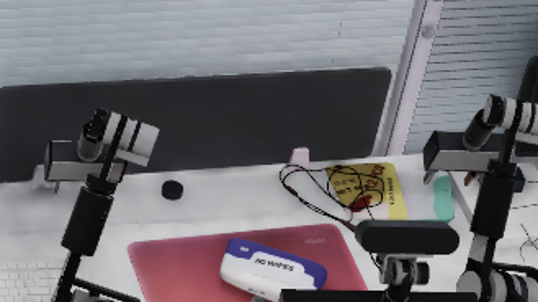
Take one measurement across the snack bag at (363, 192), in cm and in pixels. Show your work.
True size: about 13.1 cm
Edge pixels: (337, 194), (400, 190)
Apparent size = sqrt((400 - 337)^2 + (194 - 190)^2) = 63 px
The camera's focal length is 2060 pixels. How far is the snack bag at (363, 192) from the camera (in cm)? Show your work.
Distance from the camera = focal length * true size / apparent size = 2060 * 13.1 / 63 = 428.3 cm
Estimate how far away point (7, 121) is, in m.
3.957
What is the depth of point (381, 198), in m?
4.195
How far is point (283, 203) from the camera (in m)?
4.183
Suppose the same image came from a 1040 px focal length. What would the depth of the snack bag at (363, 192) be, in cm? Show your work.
Distance from the camera = focal length * true size / apparent size = 1040 * 13.1 / 63 = 216.3 cm
